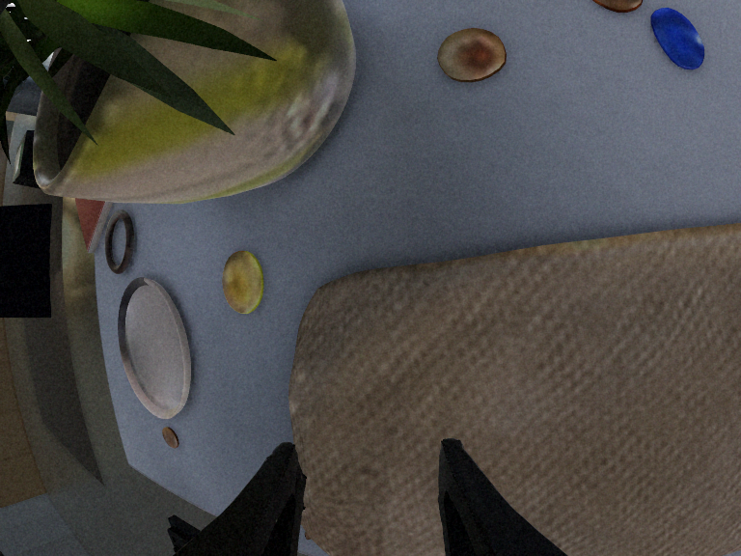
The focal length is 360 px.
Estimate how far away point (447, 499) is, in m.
0.080
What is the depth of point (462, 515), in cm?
6.4
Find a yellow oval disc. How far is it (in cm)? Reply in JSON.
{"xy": [244, 266], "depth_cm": 24.4}
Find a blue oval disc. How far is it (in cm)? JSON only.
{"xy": [665, 30], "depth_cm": 11.6}
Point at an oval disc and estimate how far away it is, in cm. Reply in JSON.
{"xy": [471, 52], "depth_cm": 16.8}
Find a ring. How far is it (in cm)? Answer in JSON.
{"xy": [120, 267], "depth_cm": 32.6}
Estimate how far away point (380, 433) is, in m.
0.177
